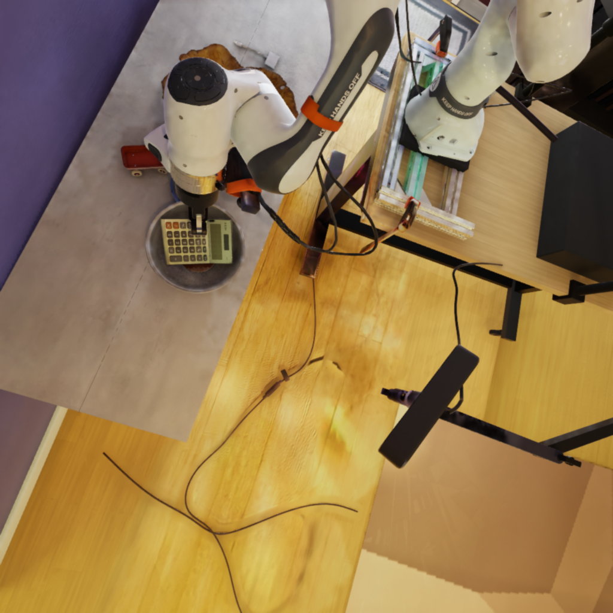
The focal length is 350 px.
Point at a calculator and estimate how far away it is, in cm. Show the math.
Position in the image: (175, 242)
Edges: (163, 241), (233, 240)
Span in pixels = √((233 − 163)² + (241 − 240)²) = 70 px
True span ≈ 14.3 cm
Depth = focal length × true span ÷ span in pixels = 350 × 14.3 ÷ 70 = 71.5 cm
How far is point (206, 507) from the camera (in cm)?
146.6
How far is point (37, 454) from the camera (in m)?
1.251
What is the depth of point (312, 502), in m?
1.592
